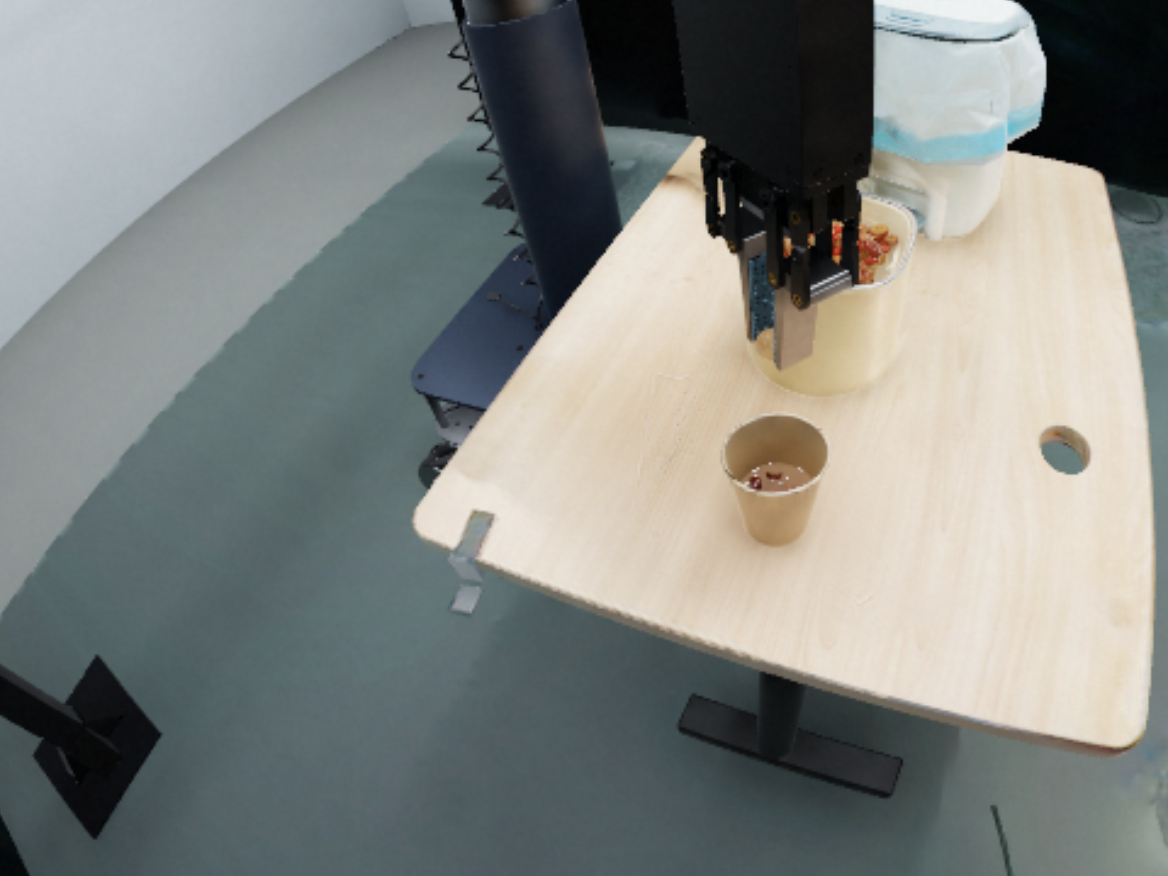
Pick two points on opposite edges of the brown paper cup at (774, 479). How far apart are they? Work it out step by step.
Actual size ~ 7.1 cm
Opposite edges: (734, 493), (829, 460)
Apparent size = sqrt((829 - 734)**2 + (493 - 460)**2) = 101 px
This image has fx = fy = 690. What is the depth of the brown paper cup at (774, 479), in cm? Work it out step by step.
Distance from the camera = focal length * actual size / apparent size = 690 * 7.1 / 101 = 48.5 cm
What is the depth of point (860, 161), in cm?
26.9
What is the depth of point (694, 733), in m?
0.921
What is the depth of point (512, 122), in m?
0.860
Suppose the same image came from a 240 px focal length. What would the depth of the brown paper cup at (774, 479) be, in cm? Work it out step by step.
Distance from the camera = focal length * actual size / apparent size = 240 * 7.1 / 101 = 16.9 cm
